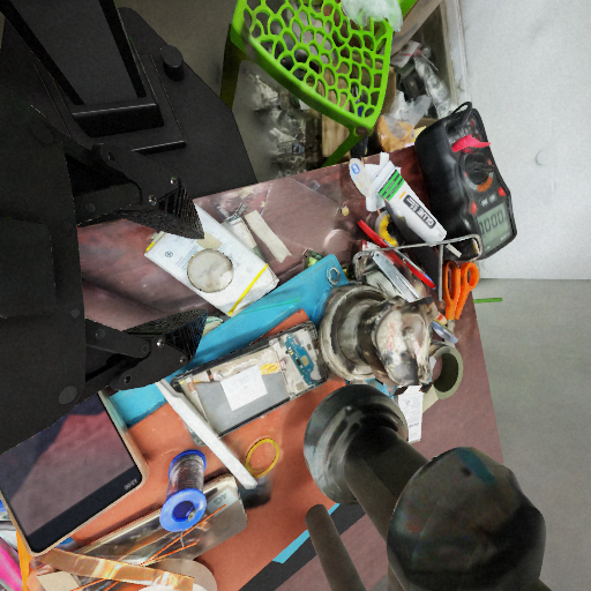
(1) Which way is point (274, 448) from the gripper, left or right? Answer in a sentence.
Solution: The answer is right.
(2) the opened phone @ (245, 388) relative to the jaws, all three axes please
Answer in a sentence.
Solution: Go 28 mm to the right, 107 mm down and 18 mm forward.
(3) Does the tape roll @ (448, 386) sit on the left-hand side of the gripper in this picture?
Solution: No
(4) How far must the end effector move forward until its tips are level with the silver round container @ (209, 266)? Tell me briefly.
Solution: 12 mm forward.
(5) Please tell me how far I should go up or down in the gripper's own frame to center on the silver round container @ (209, 266). Answer in a sentence.
Solution: It's 8 mm up.
(6) Find the gripper displacement, left-right and up-down in the camera view, that aligns it with the orange scissors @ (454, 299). Tell me briefly.
Solution: Roughly 307 mm to the right and 37 mm down.
(7) Can you tell how far the tape roll @ (448, 386) is from the camera? Tell me briefly.
Solution: 348 mm or so.
(8) so is the multimeter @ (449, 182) left of the tool tip or what
Solution: No
